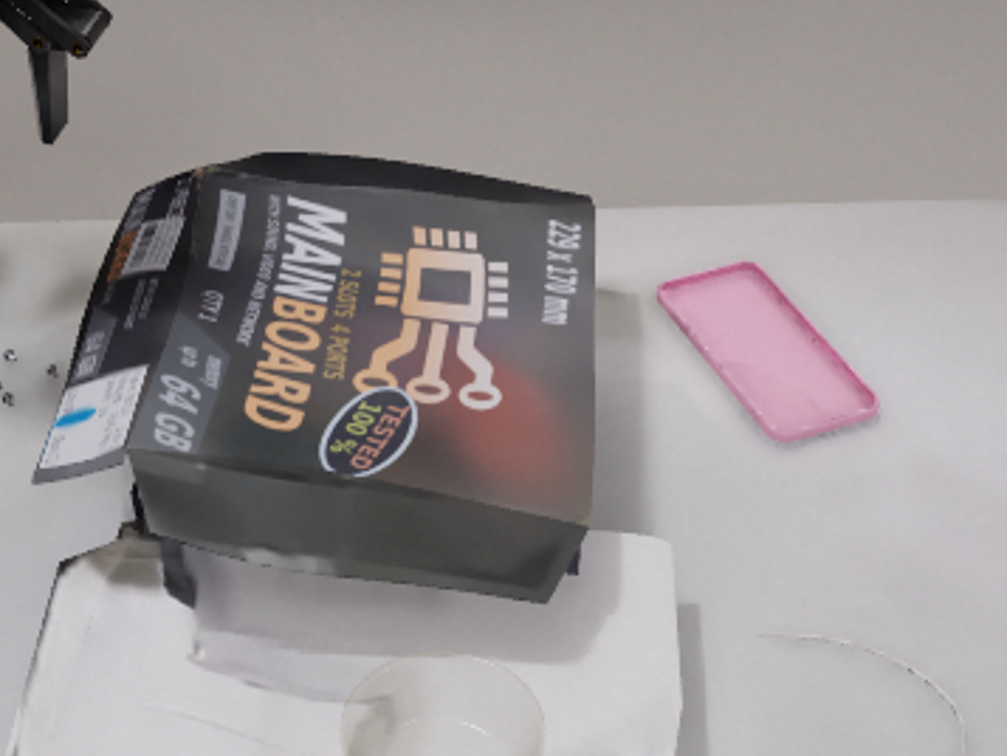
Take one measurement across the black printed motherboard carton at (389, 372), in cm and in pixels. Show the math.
True span ≈ 28.8 cm
Edges: (79, 328), (594, 401)
Span in pixels = √((594 - 79)² + (401 - 328)²) = 520 px
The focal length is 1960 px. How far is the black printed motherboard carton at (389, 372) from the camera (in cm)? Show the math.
Depth = focal length · true span / span in pixels = 1960 · 28.8 / 520 = 108.6 cm
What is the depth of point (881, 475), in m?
1.17
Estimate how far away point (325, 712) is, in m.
0.97
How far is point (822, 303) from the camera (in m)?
1.30
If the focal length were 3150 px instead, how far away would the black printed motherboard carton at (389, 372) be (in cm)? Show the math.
Depth = focal length · true span / span in pixels = 3150 · 28.8 / 520 = 174.5 cm
